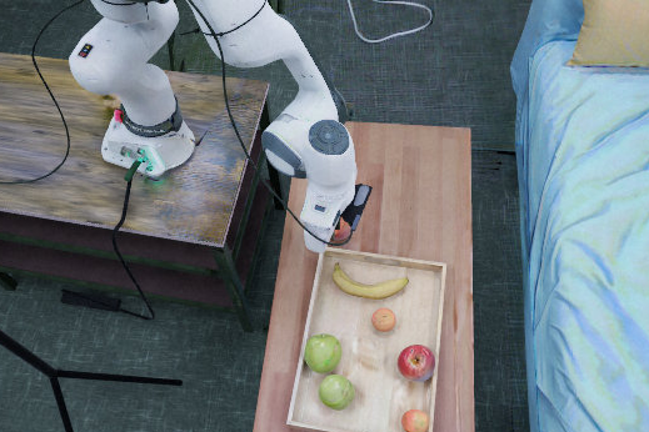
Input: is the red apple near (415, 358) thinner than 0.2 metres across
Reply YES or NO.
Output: YES
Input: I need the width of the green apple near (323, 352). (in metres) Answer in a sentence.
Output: I'd put it at 0.08 metres.
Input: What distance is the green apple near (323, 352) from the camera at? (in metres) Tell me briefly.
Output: 1.25 metres.
